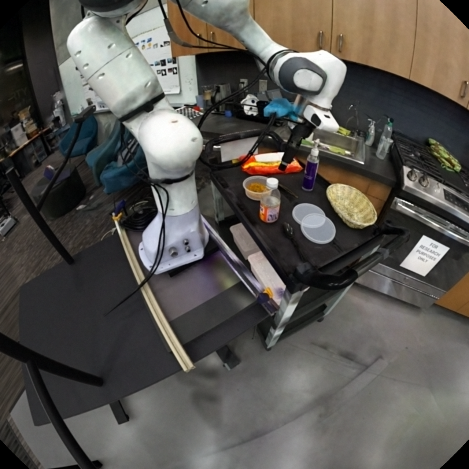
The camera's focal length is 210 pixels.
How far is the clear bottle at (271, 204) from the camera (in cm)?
66.3
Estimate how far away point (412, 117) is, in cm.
94.0
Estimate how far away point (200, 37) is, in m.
0.27
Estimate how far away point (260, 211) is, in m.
0.68
